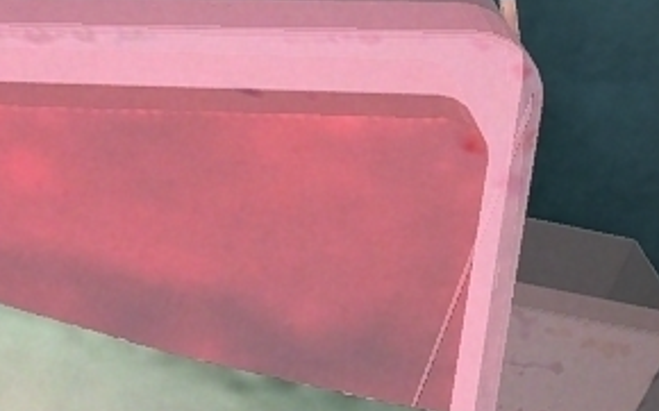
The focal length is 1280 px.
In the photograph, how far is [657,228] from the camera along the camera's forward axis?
0.234m

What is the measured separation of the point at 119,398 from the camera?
0.148 m

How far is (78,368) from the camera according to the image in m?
0.145

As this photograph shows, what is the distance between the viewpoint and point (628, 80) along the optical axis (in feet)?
0.716

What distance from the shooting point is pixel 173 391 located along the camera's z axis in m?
0.148

